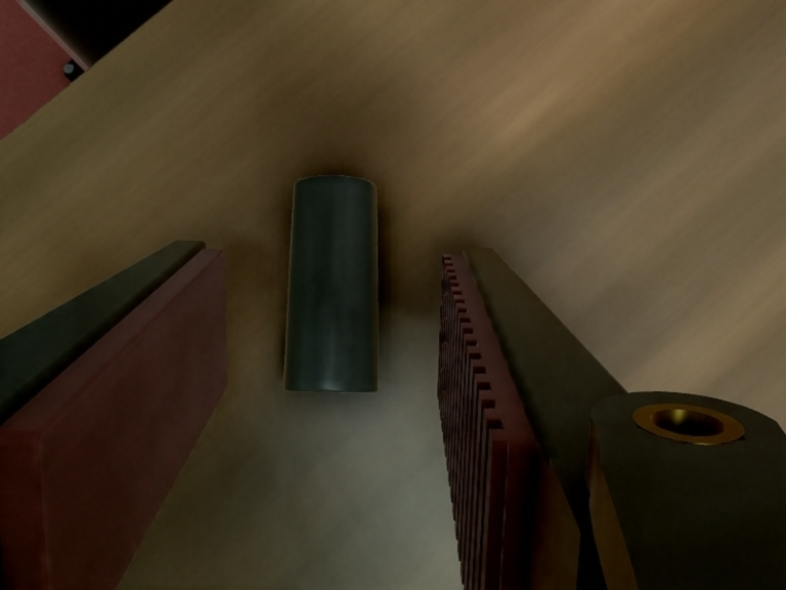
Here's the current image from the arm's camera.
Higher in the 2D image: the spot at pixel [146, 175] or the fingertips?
the spot at pixel [146, 175]
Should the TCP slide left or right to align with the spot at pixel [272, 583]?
left
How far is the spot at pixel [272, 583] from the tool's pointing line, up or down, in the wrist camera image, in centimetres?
down 5.5 cm
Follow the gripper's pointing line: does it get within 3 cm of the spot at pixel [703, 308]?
no
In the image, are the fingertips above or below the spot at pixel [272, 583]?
above
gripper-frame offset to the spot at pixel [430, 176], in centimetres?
right 1.6 cm; up 1.6 cm; forward 4.7 cm
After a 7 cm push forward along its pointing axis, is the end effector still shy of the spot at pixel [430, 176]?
no
